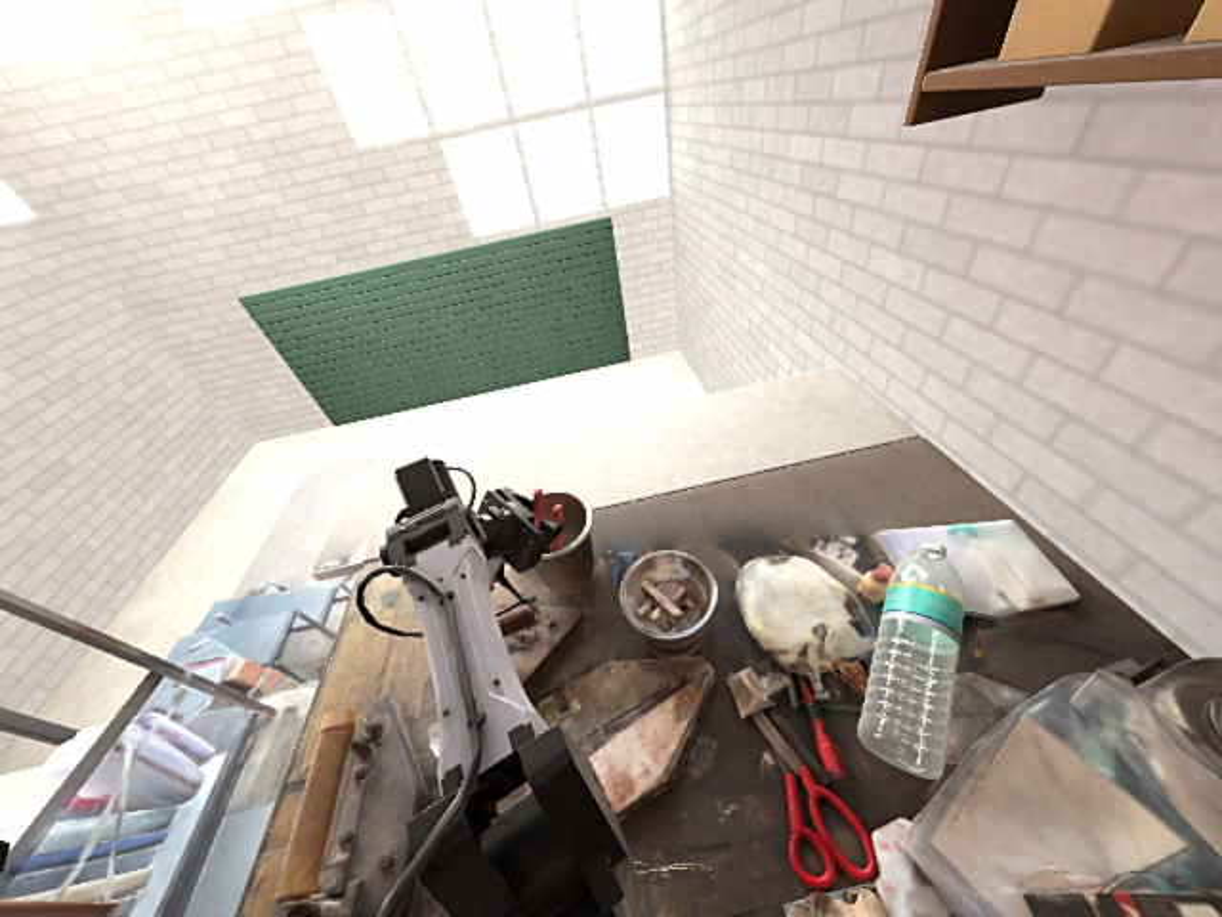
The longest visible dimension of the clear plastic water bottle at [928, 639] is 26.7 cm.
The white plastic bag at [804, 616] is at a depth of 55.1 cm.
